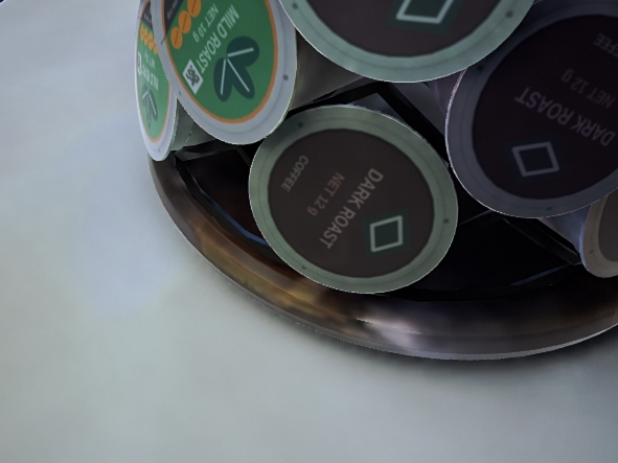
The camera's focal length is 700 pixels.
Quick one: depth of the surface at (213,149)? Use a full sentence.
By my estimate, the surface at (213,149) is 195mm from the camera.
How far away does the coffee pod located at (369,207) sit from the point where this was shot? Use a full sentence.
The z-distance from the camera to the coffee pod located at (369,207) is 164mm.
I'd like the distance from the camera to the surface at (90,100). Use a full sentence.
Relative to the camera, the surface at (90,100) sits at a depth of 282mm.
